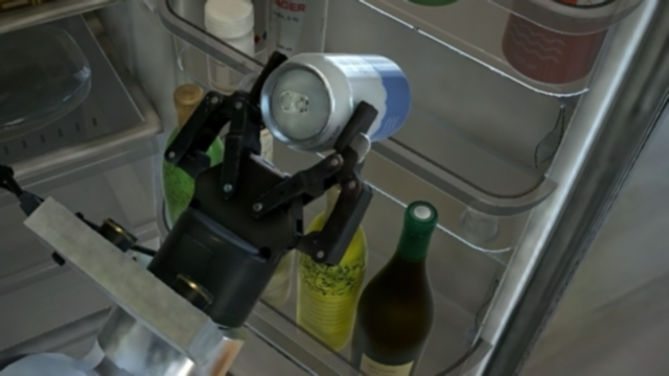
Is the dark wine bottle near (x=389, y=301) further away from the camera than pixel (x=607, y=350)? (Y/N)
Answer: N
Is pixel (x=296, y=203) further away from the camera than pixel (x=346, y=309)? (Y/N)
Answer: N
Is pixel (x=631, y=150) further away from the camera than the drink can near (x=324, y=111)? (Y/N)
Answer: Y
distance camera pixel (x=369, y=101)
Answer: approx. 52.9 centimeters
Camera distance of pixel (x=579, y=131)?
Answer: approx. 57.0 centimeters
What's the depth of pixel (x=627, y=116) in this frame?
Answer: approx. 58.3 centimeters
